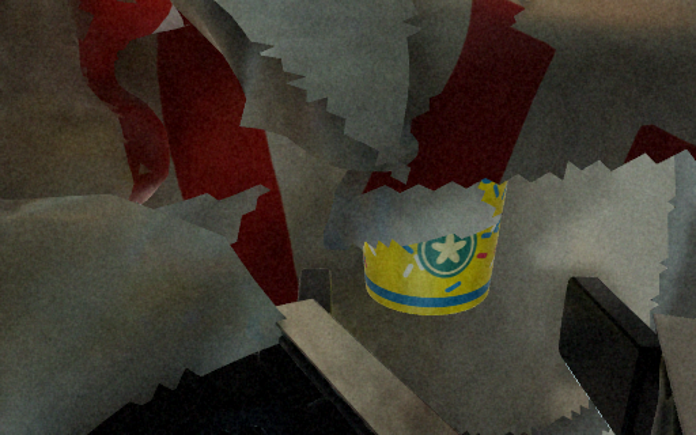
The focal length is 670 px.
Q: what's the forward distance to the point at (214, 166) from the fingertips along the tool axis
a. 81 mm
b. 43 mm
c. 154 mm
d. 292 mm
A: b. 43 mm
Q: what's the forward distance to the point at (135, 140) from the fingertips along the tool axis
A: 10 mm
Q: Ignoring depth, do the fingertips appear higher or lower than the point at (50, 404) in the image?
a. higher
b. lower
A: a. higher
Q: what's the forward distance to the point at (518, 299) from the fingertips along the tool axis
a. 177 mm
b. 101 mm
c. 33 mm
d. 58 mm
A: d. 58 mm
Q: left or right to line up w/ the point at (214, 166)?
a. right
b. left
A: b. left
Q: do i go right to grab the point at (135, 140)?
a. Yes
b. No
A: b. No
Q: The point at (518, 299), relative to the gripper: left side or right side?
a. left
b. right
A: b. right
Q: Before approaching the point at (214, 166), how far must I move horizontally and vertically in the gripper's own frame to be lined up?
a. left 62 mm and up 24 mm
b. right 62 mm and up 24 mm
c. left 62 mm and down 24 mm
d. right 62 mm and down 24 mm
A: a. left 62 mm and up 24 mm
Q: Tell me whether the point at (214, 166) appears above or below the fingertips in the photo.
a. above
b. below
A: a. above
